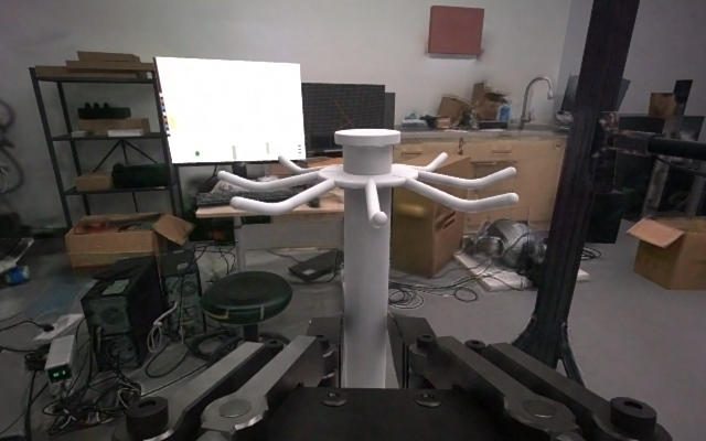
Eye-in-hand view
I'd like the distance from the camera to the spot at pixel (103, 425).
~129.7 centimeters
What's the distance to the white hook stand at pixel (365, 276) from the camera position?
~15.0 centimeters
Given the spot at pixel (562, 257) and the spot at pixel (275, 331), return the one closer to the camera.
the spot at pixel (562, 257)
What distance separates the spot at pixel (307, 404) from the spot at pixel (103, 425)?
~163.2 centimeters
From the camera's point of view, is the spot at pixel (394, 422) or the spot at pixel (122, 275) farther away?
the spot at pixel (122, 275)
